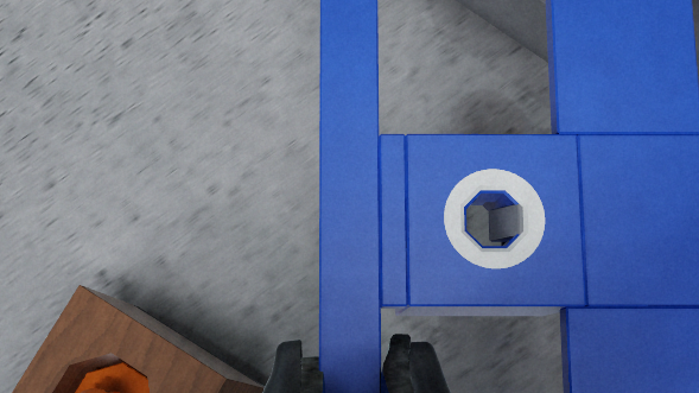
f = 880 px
Question: Between point 62,356 and point 166,243, what's closest to the camera?
Answer: point 62,356

Question: Estimate, in the real 3D scene, the distance from point 166,243 to point 364,236. Use m. Just the number.
Answer: 0.148

Question: Determine whether point 572,251 is positioned at a distance of less than 0.2 m from the camera. Answer yes or no.
Answer: Yes

Question: Tell me if point 685,65 is nearer to the camera than 0.06 m. Answer yes or no.
Answer: No

Question: Could you estimate how far point 596,245 is from the camera? Use m. Just the number.
Answer: 0.131

